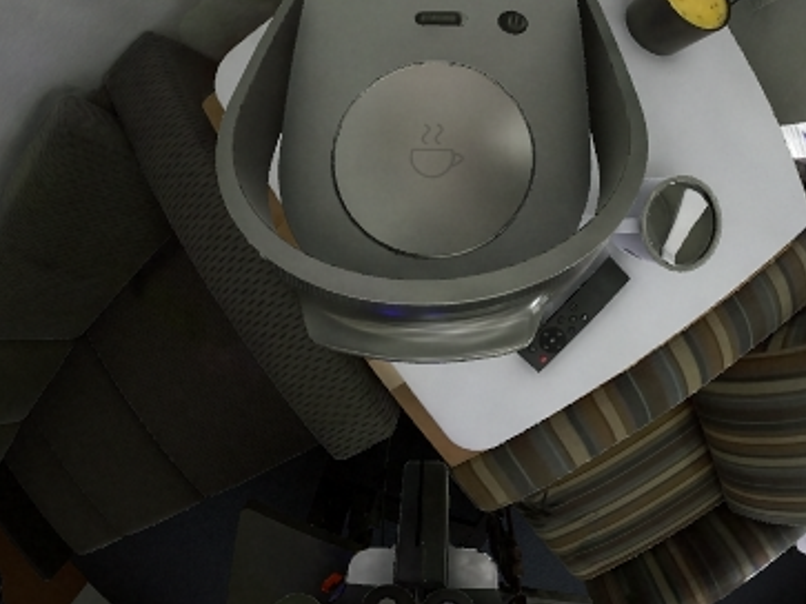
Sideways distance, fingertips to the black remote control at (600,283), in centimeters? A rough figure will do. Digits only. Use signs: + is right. 17
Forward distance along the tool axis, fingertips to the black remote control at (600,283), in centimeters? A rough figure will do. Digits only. 31
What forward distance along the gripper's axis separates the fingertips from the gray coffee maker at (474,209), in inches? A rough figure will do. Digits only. 2
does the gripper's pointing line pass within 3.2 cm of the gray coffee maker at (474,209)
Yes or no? No
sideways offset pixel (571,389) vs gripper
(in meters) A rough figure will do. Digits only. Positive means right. 0.15
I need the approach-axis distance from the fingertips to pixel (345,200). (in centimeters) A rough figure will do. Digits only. 5
